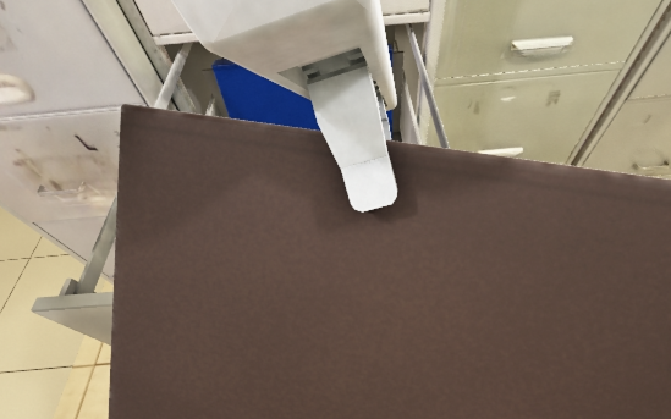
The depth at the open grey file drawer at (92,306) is 33.1 cm.
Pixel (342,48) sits 8.5 cm from the camera.
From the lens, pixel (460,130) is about 90.8 cm away.
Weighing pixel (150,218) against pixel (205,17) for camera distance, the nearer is pixel (205,17).
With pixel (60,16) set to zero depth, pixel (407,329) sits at -34.1 cm.
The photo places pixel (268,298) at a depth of 16.2 cm.
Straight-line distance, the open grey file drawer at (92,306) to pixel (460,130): 84.6 cm.
